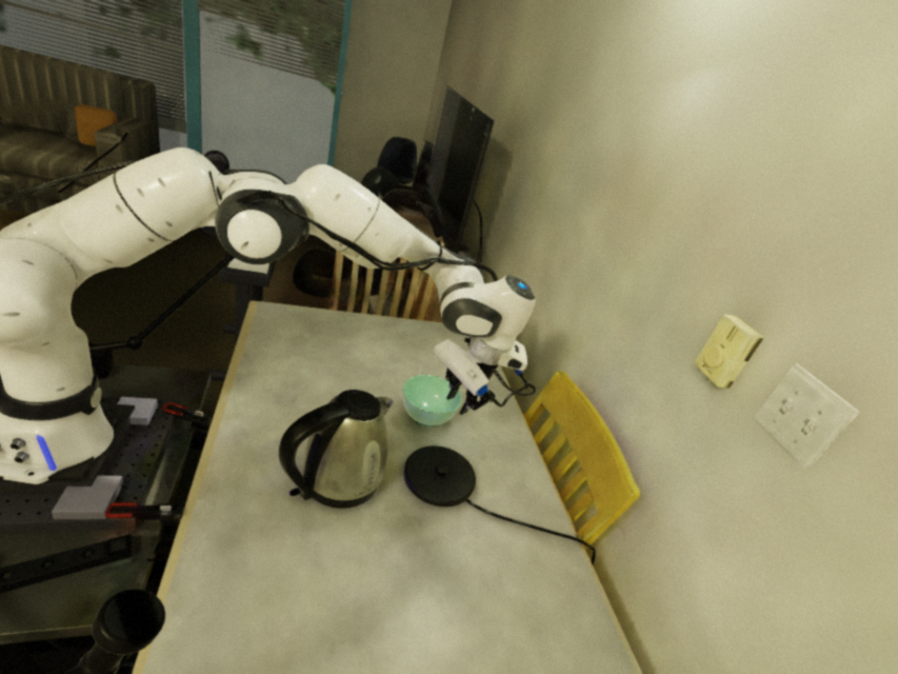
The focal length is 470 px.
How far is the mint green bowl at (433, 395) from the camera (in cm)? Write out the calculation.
Actual size ≈ 15.1 cm
Edge pixels: (409, 378), (450, 419)
Size in pixels = √((450 − 409)² + (419 − 378)²) = 58 px
Distance = focal length × actual size / size in pixels = 470 × 15.1 / 58 = 122.4 cm
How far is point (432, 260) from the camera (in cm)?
90.2
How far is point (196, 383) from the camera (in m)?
1.116
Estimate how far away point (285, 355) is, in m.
1.254
